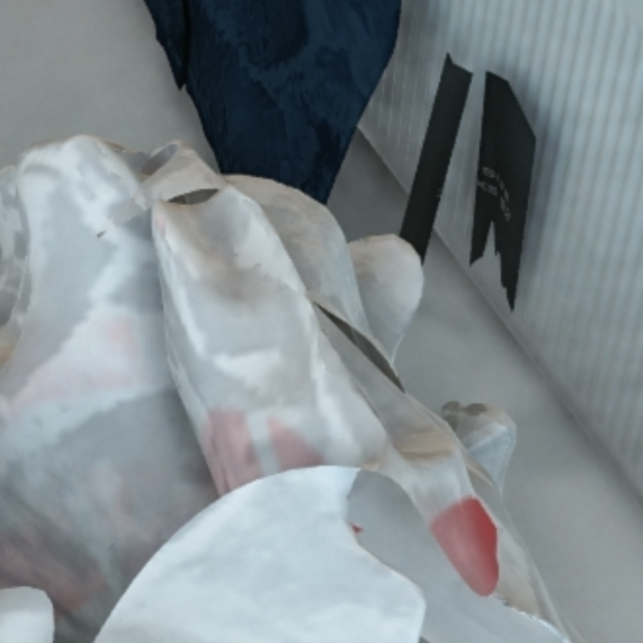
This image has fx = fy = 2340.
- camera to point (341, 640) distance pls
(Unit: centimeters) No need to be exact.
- ~49 cm
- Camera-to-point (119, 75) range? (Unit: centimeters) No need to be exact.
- ~81 cm
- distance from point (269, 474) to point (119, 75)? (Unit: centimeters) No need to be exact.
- ~33 cm
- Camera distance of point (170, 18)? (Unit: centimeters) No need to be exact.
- ~80 cm
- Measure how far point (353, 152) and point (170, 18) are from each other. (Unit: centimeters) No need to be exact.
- ~8 cm
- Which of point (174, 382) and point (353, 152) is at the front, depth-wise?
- Point (174, 382)
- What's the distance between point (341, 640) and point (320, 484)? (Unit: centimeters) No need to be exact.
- ~3 cm
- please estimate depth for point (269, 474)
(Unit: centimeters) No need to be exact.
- ~51 cm
